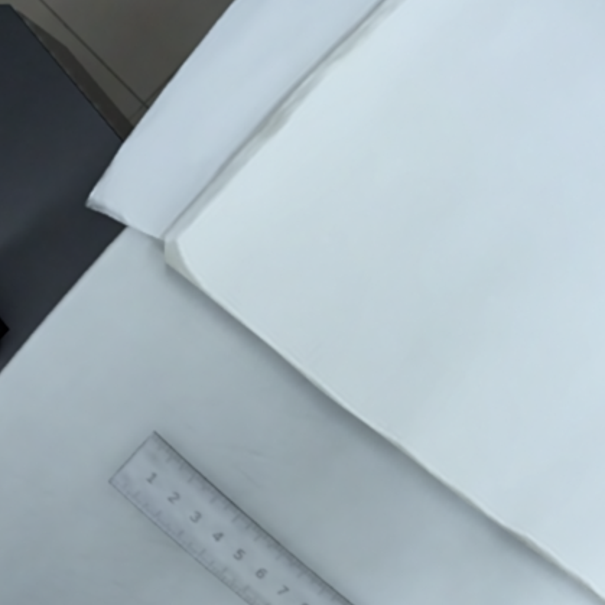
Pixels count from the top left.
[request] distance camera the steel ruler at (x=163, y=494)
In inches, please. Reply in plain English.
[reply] The steel ruler at (x=163, y=494) has a depth from the camera of 9.8 in.
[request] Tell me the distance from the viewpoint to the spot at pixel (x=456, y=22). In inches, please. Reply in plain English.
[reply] From where the picture was taken, the spot at pixel (x=456, y=22) is about 9.0 in away.
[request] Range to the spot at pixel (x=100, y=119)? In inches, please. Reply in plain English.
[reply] The depth of the spot at pixel (x=100, y=119) is 30.6 in.
